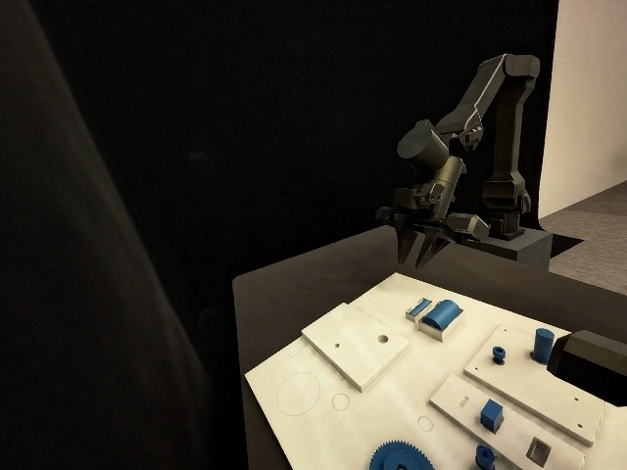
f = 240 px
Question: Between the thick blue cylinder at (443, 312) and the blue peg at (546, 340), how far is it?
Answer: 0.117 m.

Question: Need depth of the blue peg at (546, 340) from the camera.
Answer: 0.282 m.

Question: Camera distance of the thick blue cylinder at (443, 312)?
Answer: 0.376 m.

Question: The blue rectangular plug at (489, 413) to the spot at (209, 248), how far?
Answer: 1.285 m.

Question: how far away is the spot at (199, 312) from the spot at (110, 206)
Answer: 0.722 m.

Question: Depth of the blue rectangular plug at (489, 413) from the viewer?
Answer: 0.242 m.

